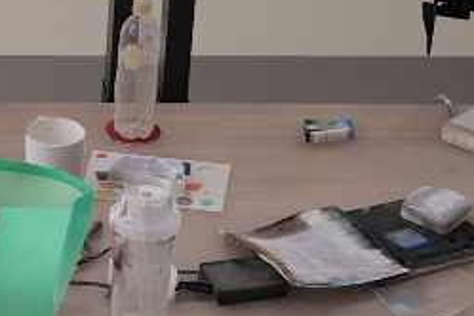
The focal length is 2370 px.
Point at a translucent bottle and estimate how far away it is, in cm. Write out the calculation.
Location: (151, 237)
Edge pixels: (112, 258), (173, 258)
Size in pixels = 173 − 112 = 61 px
Real size ≈ 8.0 cm
Depth = focal length × real size / size in pixels = 2370 × 8.0 / 61 = 310.8 cm
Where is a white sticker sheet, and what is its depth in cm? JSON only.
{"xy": [212, 179], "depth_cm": 357.5}
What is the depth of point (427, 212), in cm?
343.8
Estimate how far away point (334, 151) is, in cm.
367.3
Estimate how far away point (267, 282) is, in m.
3.27
